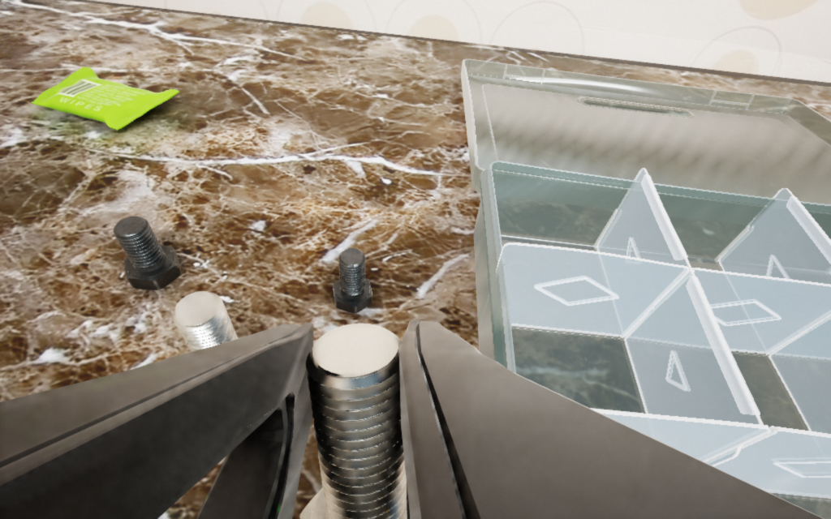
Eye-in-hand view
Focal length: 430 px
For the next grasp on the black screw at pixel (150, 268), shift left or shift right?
left
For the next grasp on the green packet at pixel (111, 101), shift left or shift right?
left
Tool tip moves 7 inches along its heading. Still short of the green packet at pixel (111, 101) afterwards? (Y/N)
Y
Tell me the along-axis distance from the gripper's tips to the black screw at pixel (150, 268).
12 centimetres
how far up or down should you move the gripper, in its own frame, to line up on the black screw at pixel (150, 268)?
down by 3 centimetres
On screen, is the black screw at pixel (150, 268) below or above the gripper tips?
above
